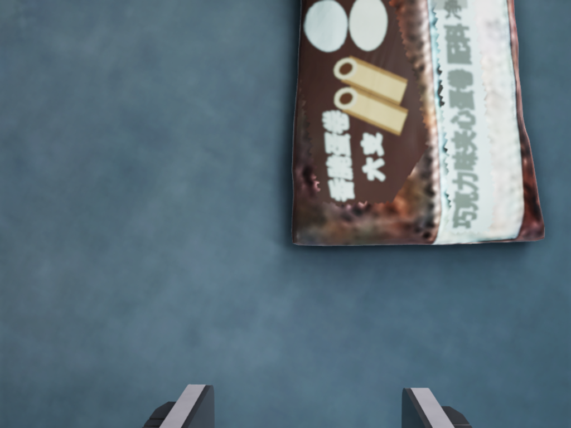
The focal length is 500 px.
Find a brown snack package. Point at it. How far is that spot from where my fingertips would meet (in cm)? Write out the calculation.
Where the fingertips would meet: pixel (306, 423), depth ≈ 14.2 cm
Brown snack package: pixel (414, 120), depth ≈ 19.7 cm
Ahead = object depth - fingertip depth = 19.7 - 14.2 = 5.5 cm
Right of the fingertips ≈ 4.4 cm
Down from the fingertips ≈ -9.6 cm
Distance = sqrt(ahead^2 + right^2 + down^2) = sqrt(5.5^2 + 4.4^2 + (-9.6)^2) = 11.9 cm
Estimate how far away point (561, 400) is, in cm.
20.7
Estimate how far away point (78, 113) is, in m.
0.228
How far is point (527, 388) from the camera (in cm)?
20.8
